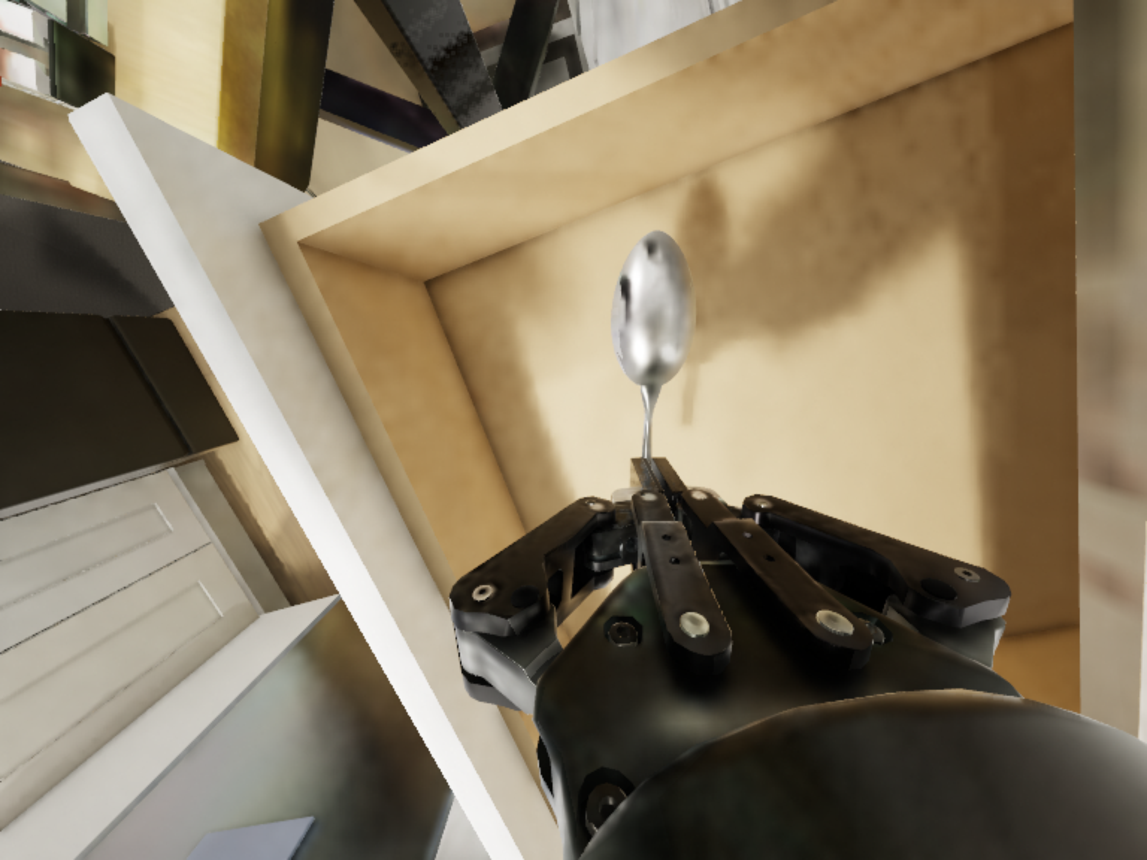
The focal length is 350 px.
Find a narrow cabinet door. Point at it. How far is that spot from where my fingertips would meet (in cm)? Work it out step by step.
Where the fingertips would meet: pixel (647, 482), depth ≈ 16.8 cm
Narrow cabinet door: pixel (36, 551), depth ≈ 74.1 cm
Ahead = object depth - fingertip depth = 74.1 - 16.8 = 57.3 cm
Right of the fingertips ≈ -115.6 cm
Down from the fingertips ≈ 23.1 cm
Straight-line distance = sqrt(ahead^2 + right^2 + down^2) = sqrt(57.3^2 + (-115.6)^2 + 23.1^2) = 131.1 cm
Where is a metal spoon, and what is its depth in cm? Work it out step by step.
Pixel: (636, 311)
Edge pixels: (614, 347), (691, 347)
Apparent size = 691 - 614 = 77 px
Physical size ≈ 3.2 cm
Distance from the camera = focal length * physical size / apparent size = 350 * 3.2 / 77 = 14.5 cm
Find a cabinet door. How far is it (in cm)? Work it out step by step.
Pixel: (57, 669)
Edge pixels: (55, 624), (134, 720)
Apparent size = sqrt((134 - 55)^2 + (720 - 624)^2) = 124 px
Physical size ≈ 26.9 cm
Distance from the camera = focal length * physical size / apparent size = 350 * 26.9 / 124 = 75.9 cm
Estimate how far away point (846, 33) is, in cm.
14.3
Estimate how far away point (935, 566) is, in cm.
8.6
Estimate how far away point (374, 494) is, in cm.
17.2
